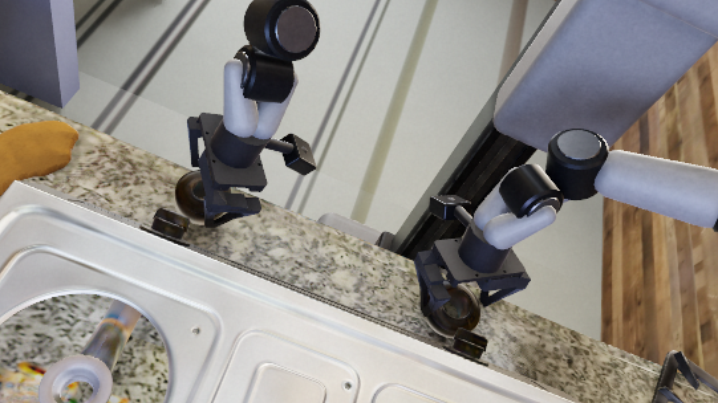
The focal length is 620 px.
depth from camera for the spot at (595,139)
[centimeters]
66.7 cm
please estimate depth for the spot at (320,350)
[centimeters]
62.3 cm
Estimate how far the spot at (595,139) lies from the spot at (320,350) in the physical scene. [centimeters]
36.9 cm
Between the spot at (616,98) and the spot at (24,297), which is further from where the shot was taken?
the spot at (616,98)
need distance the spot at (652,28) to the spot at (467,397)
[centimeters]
47.4 cm
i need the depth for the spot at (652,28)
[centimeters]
71.7 cm
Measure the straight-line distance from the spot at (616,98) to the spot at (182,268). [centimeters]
58.0 cm
